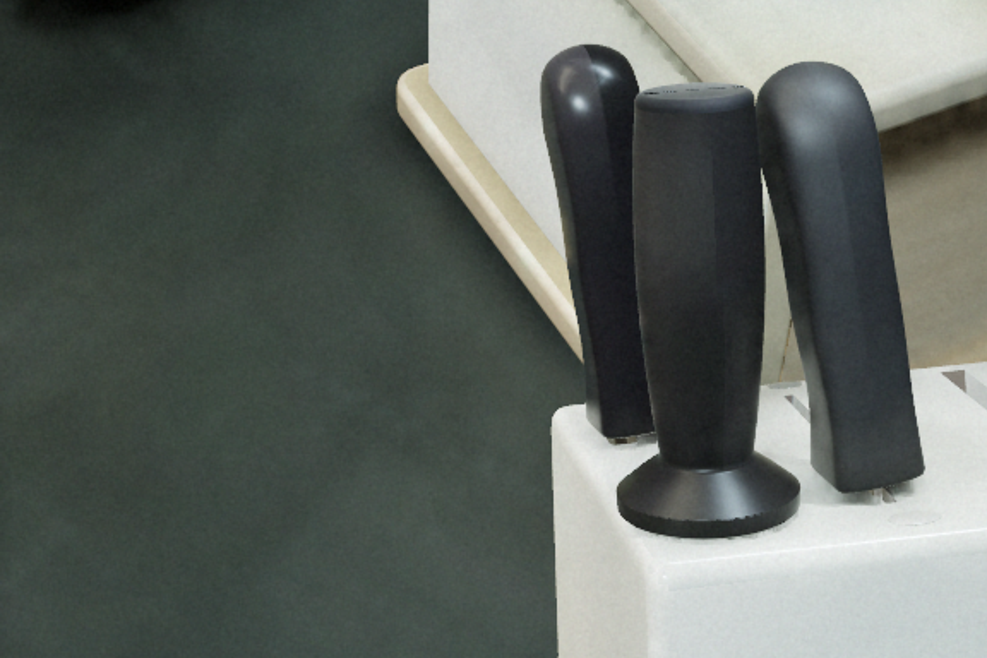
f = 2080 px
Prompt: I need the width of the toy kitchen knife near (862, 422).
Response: Around 0.6 inches.

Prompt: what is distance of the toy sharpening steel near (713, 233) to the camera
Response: Around 9.7 inches.

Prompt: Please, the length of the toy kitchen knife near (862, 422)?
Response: Around 2.1 inches.

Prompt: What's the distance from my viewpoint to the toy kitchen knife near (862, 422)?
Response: Around 10.2 inches.

